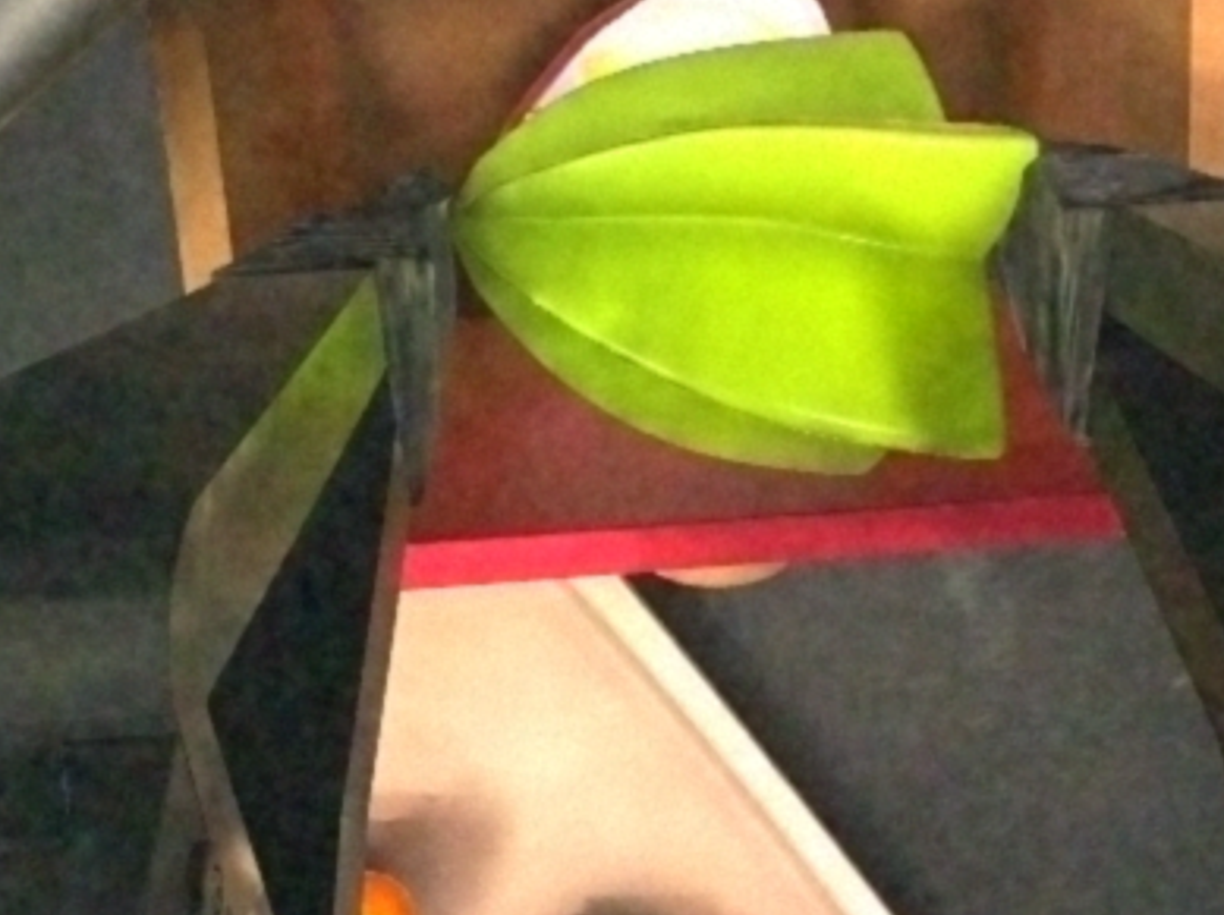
width of the green toy at pixel [731, 278] in scene: 4.8 centimetres
the green toy at pixel [731, 278] distance to camera: 13.8 centimetres
